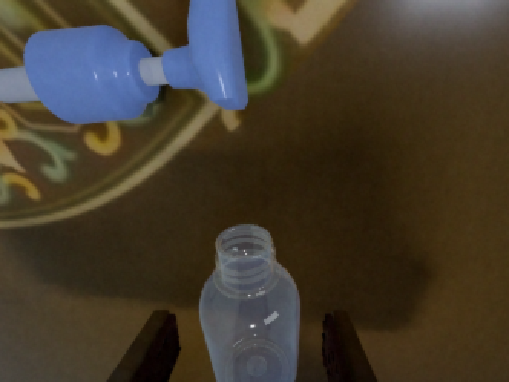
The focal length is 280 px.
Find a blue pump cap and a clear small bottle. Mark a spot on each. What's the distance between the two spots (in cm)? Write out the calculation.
Blue pump cap: pixel (91, 80), depth ~ 5.9 cm
Clear small bottle: pixel (241, 332), depth ~ 8.0 cm
Difference in the image plane ~ 6.8 cm
Depth difference = 8.0 - 5.9 = 2.1 cm
Straight-line distance = sqrt(difference in the image plane**2 + depth difference**2) = sqrt(6.8**2 + 2.1**2) = 7.1 cm
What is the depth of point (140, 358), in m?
0.07
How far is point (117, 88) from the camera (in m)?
0.06
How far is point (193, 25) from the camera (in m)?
0.06
